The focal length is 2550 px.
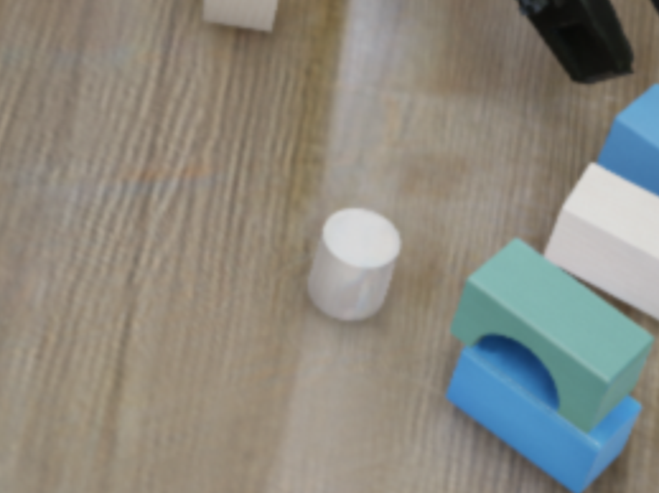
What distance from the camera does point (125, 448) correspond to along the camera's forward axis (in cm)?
87.2

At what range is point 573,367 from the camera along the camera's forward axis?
86.1 cm

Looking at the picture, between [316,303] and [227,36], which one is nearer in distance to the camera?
[316,303]

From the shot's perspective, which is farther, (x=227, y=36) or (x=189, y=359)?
(x=227, y=36)

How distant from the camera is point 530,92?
1.032 metres

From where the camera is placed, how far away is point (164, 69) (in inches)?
39.37

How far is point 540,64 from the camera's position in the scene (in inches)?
41.13

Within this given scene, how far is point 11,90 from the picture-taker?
976 millimetres

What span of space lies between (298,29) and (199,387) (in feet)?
0.640

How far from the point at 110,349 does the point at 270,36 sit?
7.15 inches

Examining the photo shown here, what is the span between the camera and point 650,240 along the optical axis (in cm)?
94.6

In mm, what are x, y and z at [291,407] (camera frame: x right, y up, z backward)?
(-13, -57, -898)

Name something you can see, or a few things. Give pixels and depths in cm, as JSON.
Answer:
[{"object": "natural wood cylinder", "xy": [365, 245], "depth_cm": 91.5}, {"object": "green block", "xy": [517, 293], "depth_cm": 87.3}, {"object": "blue block", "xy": [497, 397], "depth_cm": 89.3}]

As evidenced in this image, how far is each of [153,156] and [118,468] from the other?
0.492 feet

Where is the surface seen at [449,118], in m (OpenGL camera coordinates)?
(0.047, 0.051, -1.013)

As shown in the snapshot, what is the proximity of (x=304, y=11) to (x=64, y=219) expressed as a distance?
0.521 ft

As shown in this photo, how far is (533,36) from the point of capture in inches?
41.54

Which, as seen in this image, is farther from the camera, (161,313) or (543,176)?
(543,176)
